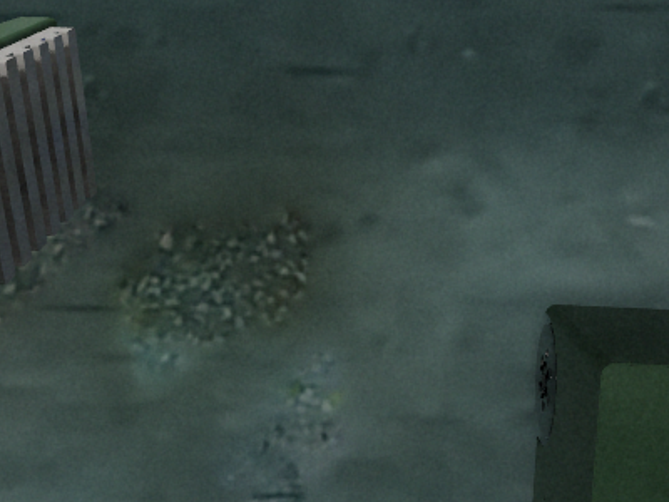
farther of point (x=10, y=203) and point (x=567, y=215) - Point (x=567, y=215)
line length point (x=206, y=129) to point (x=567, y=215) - 17 inches
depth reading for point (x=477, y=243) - 39 inches
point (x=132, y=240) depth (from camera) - 40 inches
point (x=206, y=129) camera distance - 39 inches
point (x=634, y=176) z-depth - 38 inches
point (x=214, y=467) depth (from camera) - 41 inches
